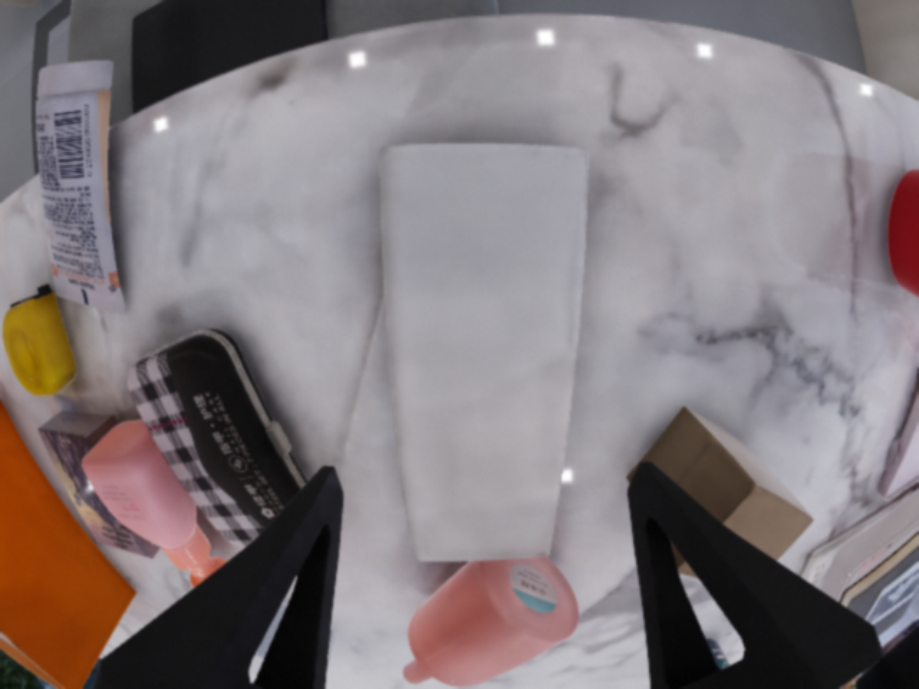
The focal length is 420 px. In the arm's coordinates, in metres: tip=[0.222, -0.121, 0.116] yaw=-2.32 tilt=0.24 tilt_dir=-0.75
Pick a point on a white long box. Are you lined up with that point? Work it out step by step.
White long box: at (473, 402)
Going straight down, the gripper lands at: (485, 436)
Offset right in the image ≈ -0.003 m
Offset up in the image ≈ 0.012 m
Image right, in the arm's axes = (cos(yaw), sin(yaw)) = (cos(-2.32), sin(-2.32)) = (-0.681, -0.732)
Image up, in the arm's axes = (-sin(yaw), cos(yaw)) = (0.732, -0.681)
Move = offset right × image right + offset up × image up = -0.003 × (-0.681, -0.732) + 0.012 × (0.732, -0.681) = (0.011, -0.006) m
New position = tip + move = (0.222, -0.121) + (0.011, -0.006) = (0.233, -0.127) m
Length of the move = √(0.011² + (-0.006)²) = 0.013 m
Lined up (within 0.02 m)? 0.013 < 0.02, so yes
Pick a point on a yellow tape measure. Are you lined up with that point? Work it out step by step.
Yellow tape measure: at (42, 356)
Going straight down, the gripper lands at: (485, 436)
Offset right in the image ≈ -0.205 m
Offset up in the image ≈ 0.021 m
Image right, in the arm's axes = (cos(yaw), sin(yaw)) = (cos(-2.32), sin(-2.32)) = (-0.681, -0.732)
Image up, in the arm's axes = (-sin(yaw), cos(yaw)) = (0.732, -0.681)
Move = offset right × image right + offset up × image up = -0.205 × (-0.681, -0.732) + 0.021 × (0.732, -0.681) = (0.155, 0.136) m
New position = tip + move = (0.222, -0.121) + (0.155, 0.136) = (0.377, 0.015) m
Length of the move = √(0.155² + 0.136²) = 0.206 m
Lined up (within 0.02 m)? 0.206 ≥ 0.02, so no
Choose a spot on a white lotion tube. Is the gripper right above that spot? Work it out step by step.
White lotion tube: at (85, 160)
Going straight down, the gripper lands at: (485, 436)
Offset right in the image ≈ -0.146 m
Offset up in the image ≈ 0.099 m
Image right, in the arm's axes = (cos(yaw), sin(yaw)) = (cos(-2.32), sin(-2.32)) = (-0.681, -0.732)
Image up, in the arm's axes = (-sin(yaw), cos(yaw)) = (0.732, -0.681)
Move = offset right × image right + offset up × image up = -0.146 × (-0.681, -0.732) + 0.099 × (0.732, -0.681) = (0.172, 0.039) m
New position = tip + move = (0.222, -0.121) + (0.172, 0.039) = (0.394, -0.082) m
Length of the move = √(0.172² + 0.039²) = 0.176 m
Lined up (within 0.02 m)? 0.176 ≥ 0.02, so no
